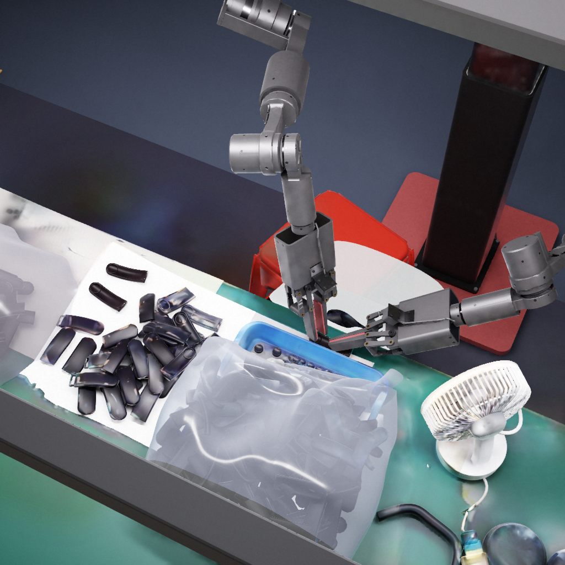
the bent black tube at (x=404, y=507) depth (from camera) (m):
1.47
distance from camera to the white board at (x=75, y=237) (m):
1.78
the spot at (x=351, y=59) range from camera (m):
3.07
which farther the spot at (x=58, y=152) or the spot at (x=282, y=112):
spot at (x=58, y=152)
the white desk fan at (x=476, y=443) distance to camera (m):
1.45
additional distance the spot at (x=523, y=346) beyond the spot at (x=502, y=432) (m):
1.05
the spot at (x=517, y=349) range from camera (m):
2.48
